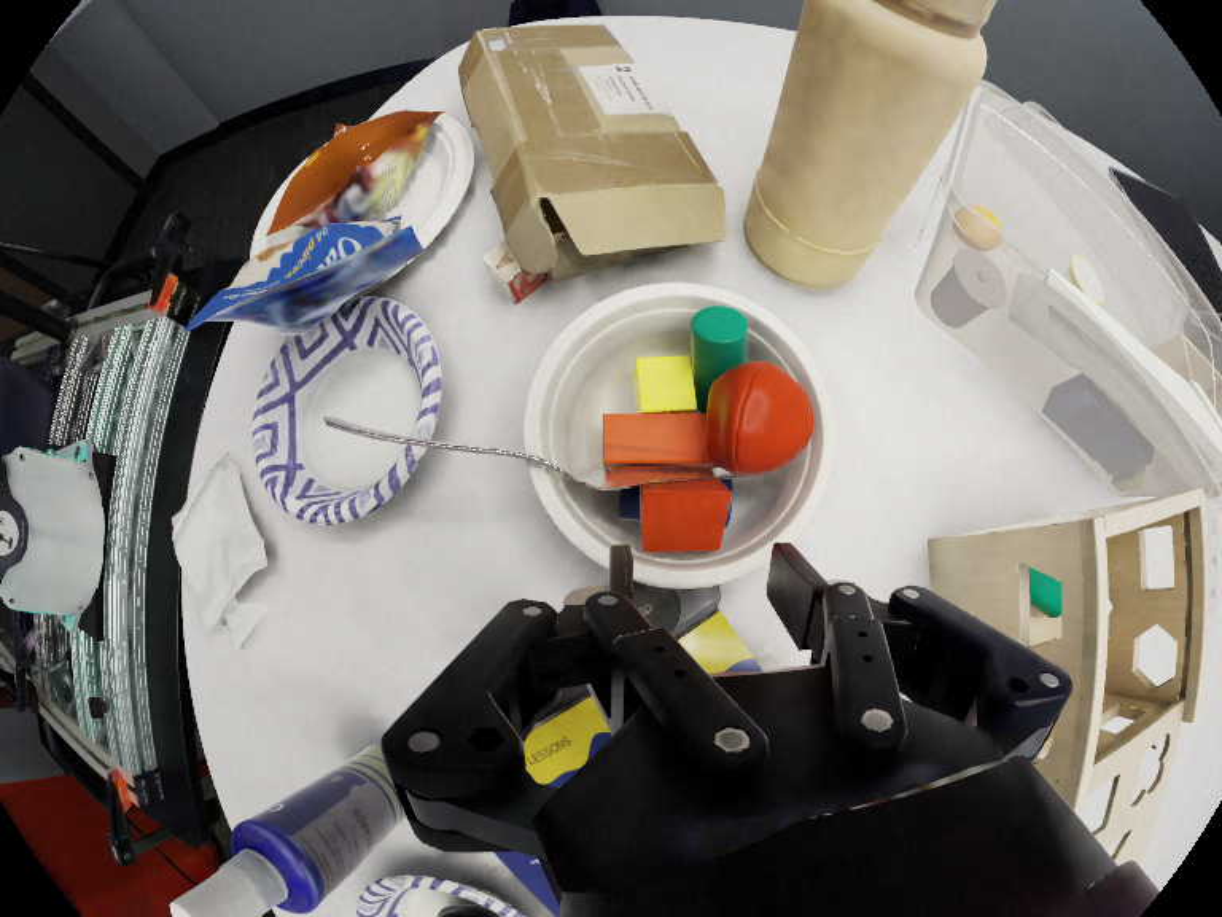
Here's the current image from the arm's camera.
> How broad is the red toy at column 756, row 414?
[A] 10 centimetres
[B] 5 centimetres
B
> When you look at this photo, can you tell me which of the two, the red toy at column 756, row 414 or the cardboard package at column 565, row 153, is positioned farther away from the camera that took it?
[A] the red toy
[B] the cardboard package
B
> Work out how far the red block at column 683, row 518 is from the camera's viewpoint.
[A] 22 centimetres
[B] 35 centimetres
A
